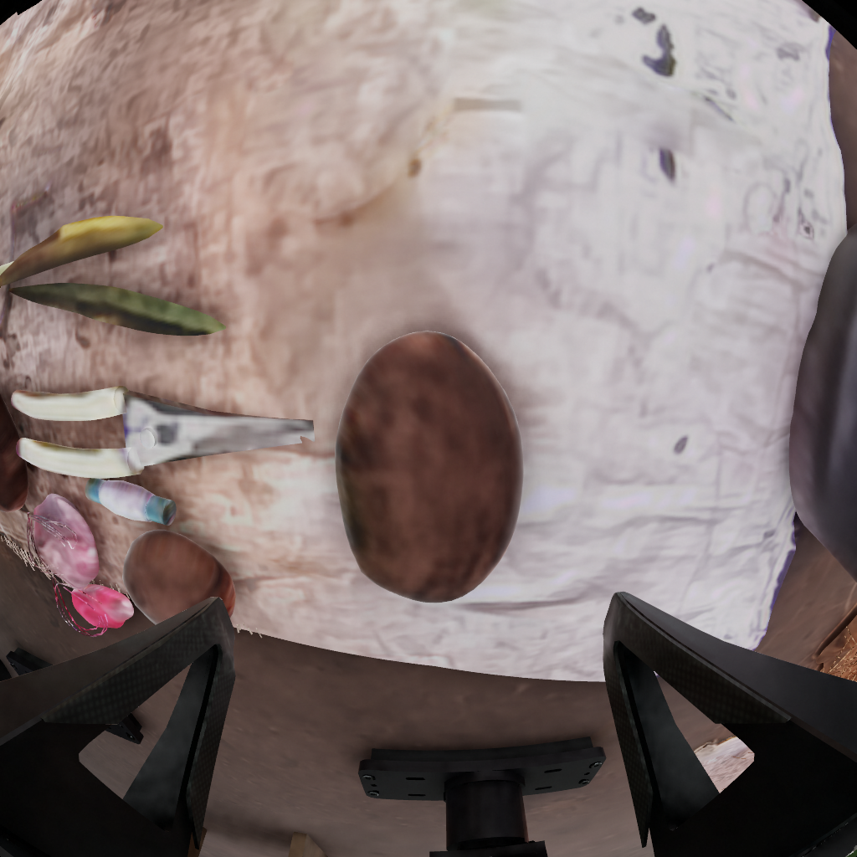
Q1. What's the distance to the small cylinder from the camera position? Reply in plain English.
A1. From where the picture was taken, the small cylinder is about 0.169 m away.

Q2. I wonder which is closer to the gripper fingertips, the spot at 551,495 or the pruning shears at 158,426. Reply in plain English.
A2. Checking the spot at 551,495 against the pruning shears, the one nearer my gripper is the spot at 551,495.

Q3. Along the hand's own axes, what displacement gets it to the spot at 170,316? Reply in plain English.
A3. Seen from the gripper's frame, the fingertips reach the spot at 170,316 by moving 0.103 m left, 0.070 m up and 0.088 m forward.

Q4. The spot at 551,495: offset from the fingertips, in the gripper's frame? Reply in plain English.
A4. In the end effector's own frame, reaching the spot at 551,495 takes a move of 0.061 m right, 0.015 m down and 0.093 m forward.

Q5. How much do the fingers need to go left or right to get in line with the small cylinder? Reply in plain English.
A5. In the left-right direction, the small cylinder is displaced from the claw by 0.149 m left.

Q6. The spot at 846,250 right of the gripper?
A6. yes

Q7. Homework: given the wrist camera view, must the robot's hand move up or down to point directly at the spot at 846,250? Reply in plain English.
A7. For pointing at the spot at 846,250, the required shift in the wrist image is up.

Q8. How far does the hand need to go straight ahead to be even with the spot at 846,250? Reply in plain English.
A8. The forward offset of the spot at 846,250 from the gripper's fingertips along the gripper's pointing direction is 0.073 m.

